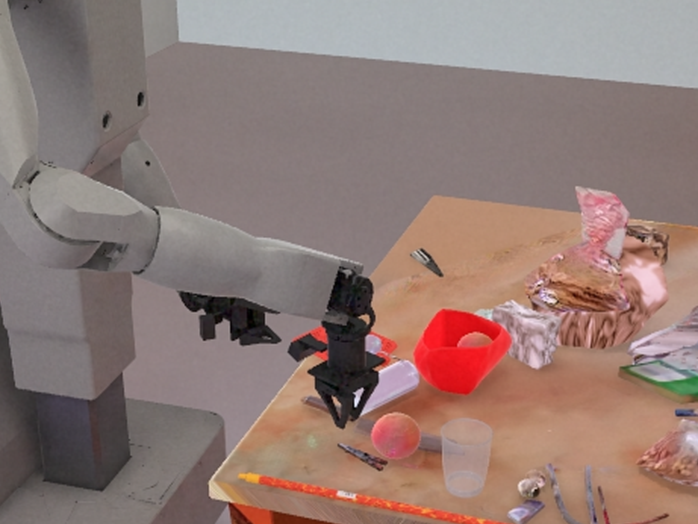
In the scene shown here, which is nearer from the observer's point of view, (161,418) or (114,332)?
(114,332)

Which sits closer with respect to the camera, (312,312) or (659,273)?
(312,312)

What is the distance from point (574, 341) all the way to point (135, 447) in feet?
2.806

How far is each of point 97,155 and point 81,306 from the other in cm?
26.5

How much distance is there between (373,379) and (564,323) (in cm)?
49.8

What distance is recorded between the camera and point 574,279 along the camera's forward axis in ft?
6.924

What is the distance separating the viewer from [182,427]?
2356 mm

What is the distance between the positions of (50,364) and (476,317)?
0.739 m

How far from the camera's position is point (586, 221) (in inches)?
82.82

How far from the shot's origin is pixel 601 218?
2094 mm

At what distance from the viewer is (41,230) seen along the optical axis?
1461 mm

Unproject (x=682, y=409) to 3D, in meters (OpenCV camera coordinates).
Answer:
(0.545, 0.242, 1.943)

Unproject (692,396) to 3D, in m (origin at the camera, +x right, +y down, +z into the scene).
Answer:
(0.572, 0.223, 1.977)

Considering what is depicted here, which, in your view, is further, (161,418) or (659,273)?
(161,418)

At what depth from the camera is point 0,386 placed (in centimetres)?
214.1

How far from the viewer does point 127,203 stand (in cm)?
151.9

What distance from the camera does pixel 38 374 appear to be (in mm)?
2072
